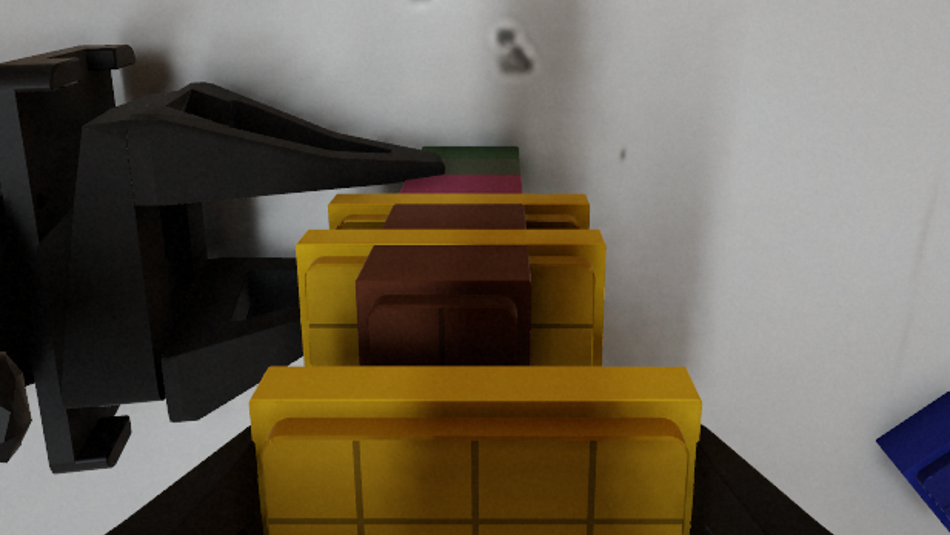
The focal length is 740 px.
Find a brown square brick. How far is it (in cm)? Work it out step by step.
Position in the image: (405, 213)
Opposite edges: (388, 216), (524, 216)
Apparent size = 524 - 388 = 136 px
True size ~ 3.1 cm
Depth = focal length * true size / apparent size = 740 * 3.1 / 136 = 16.9 cm
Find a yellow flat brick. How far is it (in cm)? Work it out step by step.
Position in the image: (368, 466)
Opposite edges: (259, 481), (694, 481)
Apparent size = 694 - 259 = 435 px
True size ~ 6.0 cm
Depth = focal length * true size / apparent size = 740 * 6.0 / 435 = 10.2 cm
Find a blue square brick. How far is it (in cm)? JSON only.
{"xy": [947, 450], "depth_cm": 25.1}
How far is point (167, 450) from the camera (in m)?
0.27
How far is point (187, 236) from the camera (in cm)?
22.0
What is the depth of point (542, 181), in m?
0.25
